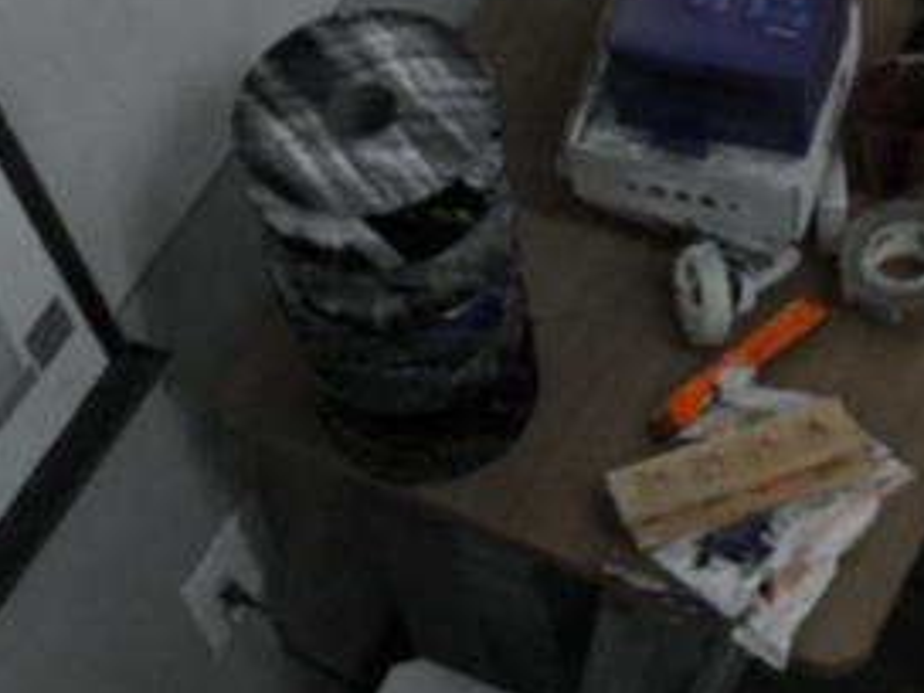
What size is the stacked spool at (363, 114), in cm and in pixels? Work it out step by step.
True span: about 20.7 cm
Edges: (339, 14), (401, 264)
Span in the image = sqrt((401 - 339)^2 + (264 - 14)^2) = 258 px
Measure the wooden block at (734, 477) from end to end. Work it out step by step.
True span: about 21.6 cm
Edges: (620, 516), (858, 436)
Span in the image = sqrt((858 - 620)^2 + (516 - 436)^2) = 251 px
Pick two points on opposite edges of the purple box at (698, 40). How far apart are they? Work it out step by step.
True span: about 20.8 cm
Edges: (611, 27), (838, 63)
Span in the image = sqrt((838 - 611)^2 + (63 - 27)^2) = 230 px
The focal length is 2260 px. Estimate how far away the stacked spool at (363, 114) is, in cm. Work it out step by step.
Distance = focal length * true span / span in the image = 2260 * 20.7 / 258 = 181.3 cm
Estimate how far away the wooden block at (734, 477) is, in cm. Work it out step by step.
Distance = focal length * true span / span in the image = 2260 * 21.6 / 251 = 194.5 cm
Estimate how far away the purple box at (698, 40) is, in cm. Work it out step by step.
Distance = focal length * true span / span in the image = 2260 * 20.8 / 230 = 204.4 cm
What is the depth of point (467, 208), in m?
1.723
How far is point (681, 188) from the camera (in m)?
2.000
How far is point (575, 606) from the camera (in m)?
2.284
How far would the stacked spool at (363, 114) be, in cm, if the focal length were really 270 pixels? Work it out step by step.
Distance = focal length * true span / span in the image = 270 * 20.7 / 258 = 21.7 cm
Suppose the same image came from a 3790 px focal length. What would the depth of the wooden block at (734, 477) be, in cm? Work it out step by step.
Distance = focal length * true span / span in the image = 3790 * 21.6 / 251 = 326.2 cm
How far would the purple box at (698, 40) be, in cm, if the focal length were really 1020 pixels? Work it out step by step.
Distance = focal length * true span / span in the image = 1020 * 20.8 / 230 = 92.2 cm
